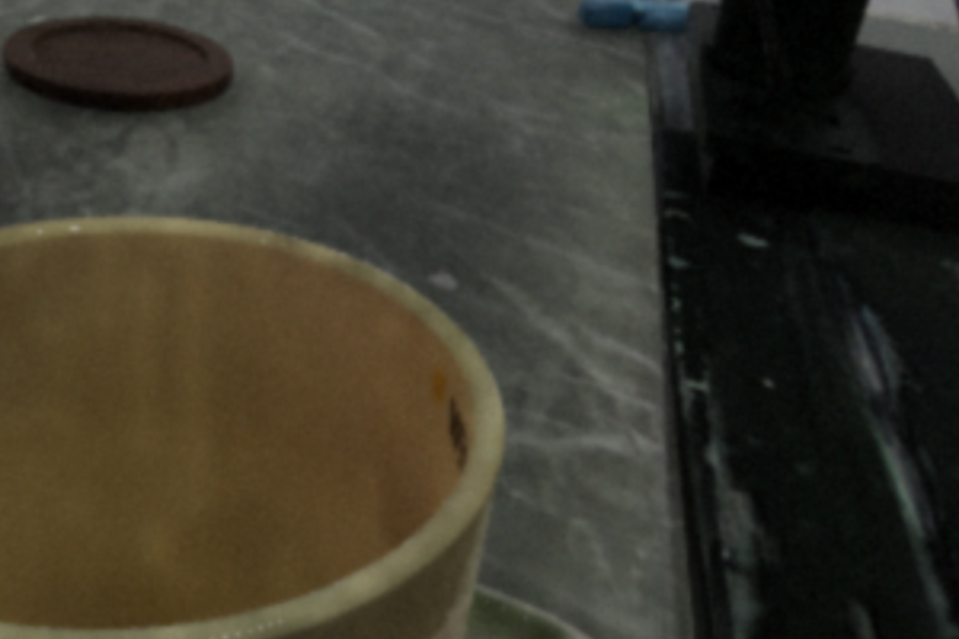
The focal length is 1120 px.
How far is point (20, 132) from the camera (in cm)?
40.7
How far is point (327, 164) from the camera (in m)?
0.43
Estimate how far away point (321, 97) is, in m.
0.48
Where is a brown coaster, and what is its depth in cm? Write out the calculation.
Pixel: (62, 49)
Endpoints: (3, 63), (232, 63)
Span in the image = 232 - 3 = 229 px
Physical span ~ 8.8 cm
Depth = focal length * physical span / span in the image = 1120 * 8.8 / 229 = 43.0 cm
